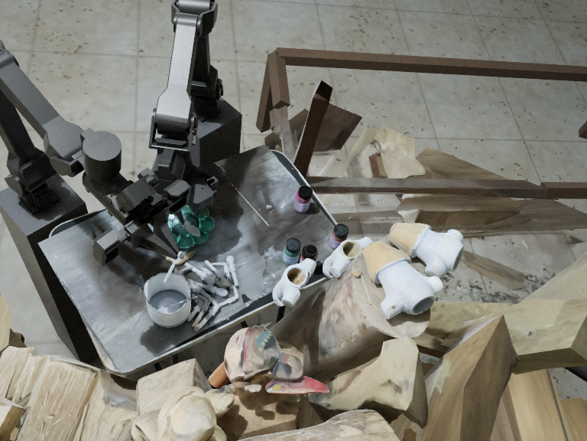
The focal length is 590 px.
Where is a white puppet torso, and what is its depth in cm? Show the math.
Pixel: (292, 284)
Endpoints: (278, 306), (308, 258)
Apparent size = sqrt((308 - 278)^2 + (306 - 258)^2) = 57 px
Actual size ≈ 11.5 cm
Depth = focal length * actual size / apparent size = 590 * 11.5 / 57 = 119.0 cm
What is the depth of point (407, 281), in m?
1.032
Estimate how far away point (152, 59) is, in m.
2.525
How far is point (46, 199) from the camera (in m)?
1.244
